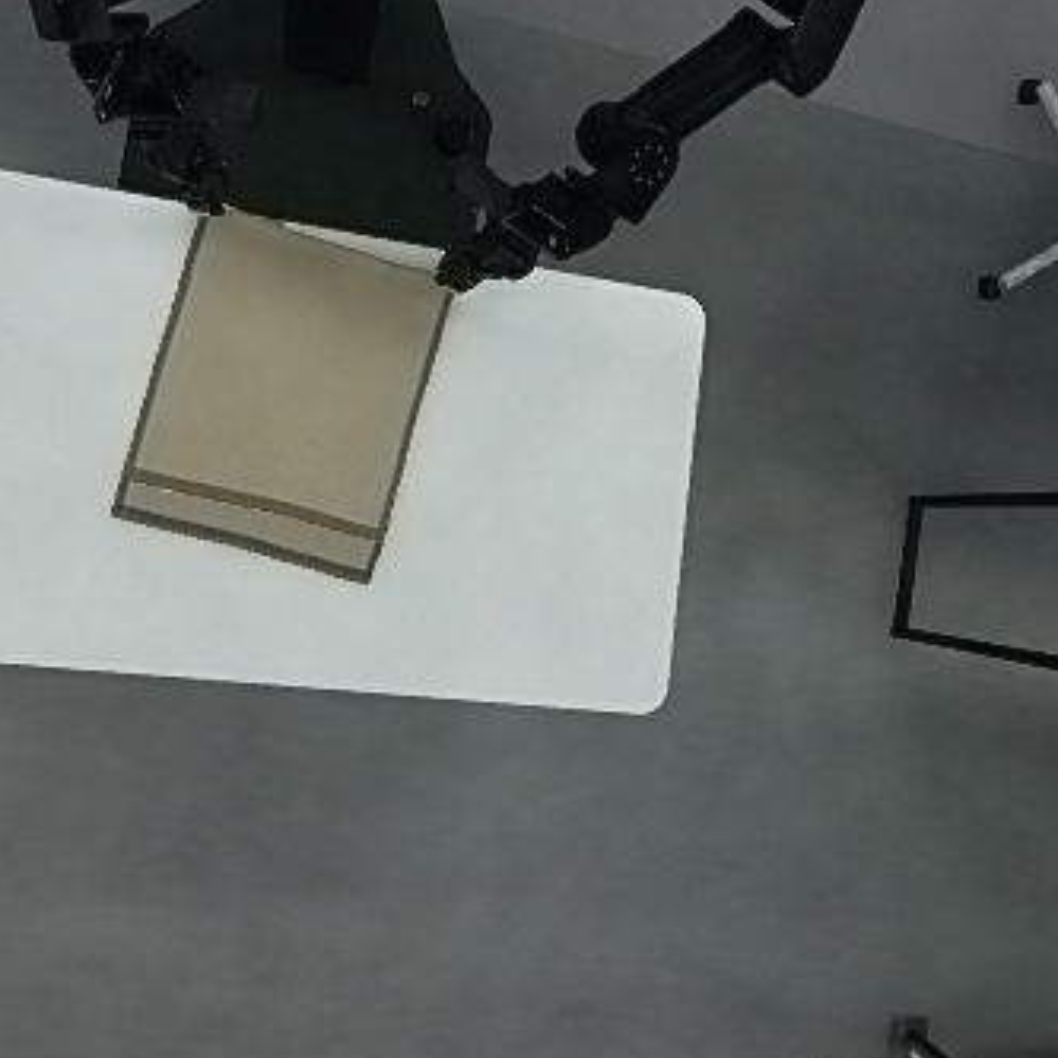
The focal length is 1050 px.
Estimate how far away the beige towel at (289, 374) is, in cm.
135.9
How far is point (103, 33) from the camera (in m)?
1.001
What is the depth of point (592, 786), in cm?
225.0
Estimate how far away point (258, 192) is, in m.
1.811
